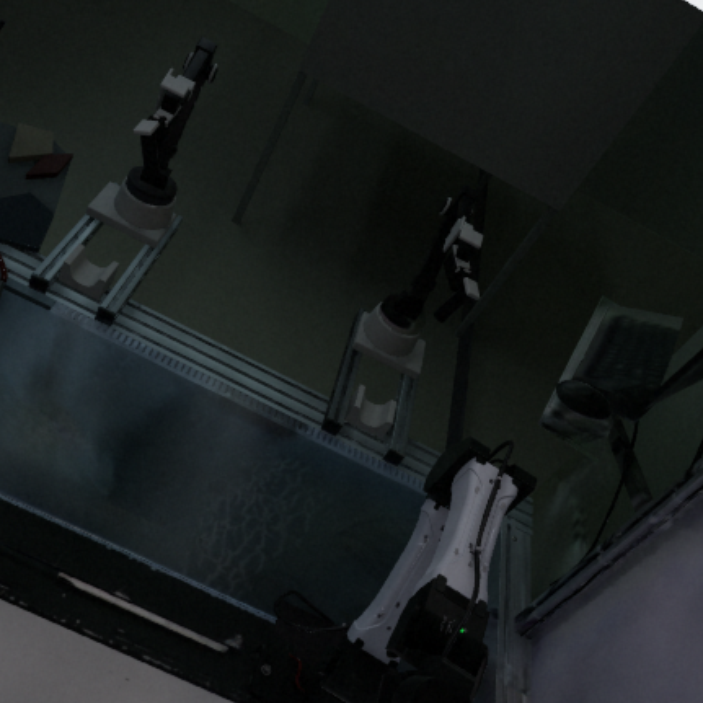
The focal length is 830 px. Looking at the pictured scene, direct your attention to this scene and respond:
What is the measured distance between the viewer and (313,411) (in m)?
1.457

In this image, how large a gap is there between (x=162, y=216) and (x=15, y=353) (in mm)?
400

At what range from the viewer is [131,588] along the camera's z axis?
1.066m

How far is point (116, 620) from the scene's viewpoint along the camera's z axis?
1034mm

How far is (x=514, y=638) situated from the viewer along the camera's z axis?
51.59 inches

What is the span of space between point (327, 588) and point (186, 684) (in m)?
0.263

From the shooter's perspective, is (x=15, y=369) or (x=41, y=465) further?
(x=15, y=369)

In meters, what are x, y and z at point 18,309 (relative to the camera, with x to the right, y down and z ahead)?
(-0.535, -0.068, 1.311)

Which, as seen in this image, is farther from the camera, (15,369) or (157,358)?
(157,358)

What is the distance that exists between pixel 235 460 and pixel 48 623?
1.283 ft

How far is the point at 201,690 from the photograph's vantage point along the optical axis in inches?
40.30

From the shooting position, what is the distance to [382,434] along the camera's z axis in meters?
1.481

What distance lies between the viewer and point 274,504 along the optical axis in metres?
1.274

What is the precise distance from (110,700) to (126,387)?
493 millimetres

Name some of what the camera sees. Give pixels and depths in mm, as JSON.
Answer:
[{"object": "tan flat block", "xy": [25, 139], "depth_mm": 1595}, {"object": "dark flat block", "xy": [22, 212], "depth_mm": 1454}]

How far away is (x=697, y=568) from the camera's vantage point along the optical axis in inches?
41.36

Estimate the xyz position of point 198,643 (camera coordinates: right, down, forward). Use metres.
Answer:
(-0.200, 0.377, 1.063)
